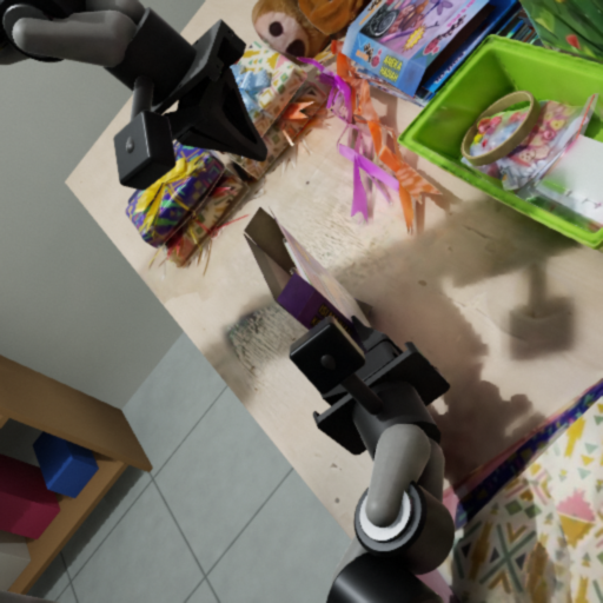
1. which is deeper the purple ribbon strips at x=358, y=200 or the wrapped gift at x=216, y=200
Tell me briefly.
The wrapped gift, by depth.
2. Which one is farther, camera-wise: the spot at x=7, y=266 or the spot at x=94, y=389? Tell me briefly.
Probably the spot at x=94, y=389.
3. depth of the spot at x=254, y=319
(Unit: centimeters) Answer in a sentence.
Its depth is about 84.4 cm.
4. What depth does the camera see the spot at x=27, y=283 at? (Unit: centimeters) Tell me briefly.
197.9 cm from the camera.
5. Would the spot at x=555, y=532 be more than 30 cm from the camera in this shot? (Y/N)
Y
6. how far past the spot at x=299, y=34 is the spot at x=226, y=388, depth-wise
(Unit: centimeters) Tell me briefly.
Around 106.2 cm deeper.
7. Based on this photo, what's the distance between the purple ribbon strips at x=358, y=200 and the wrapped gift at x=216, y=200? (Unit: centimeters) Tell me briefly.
Around 24.7 cm.
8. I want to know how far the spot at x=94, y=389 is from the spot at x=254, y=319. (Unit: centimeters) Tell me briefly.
~155.1 cm
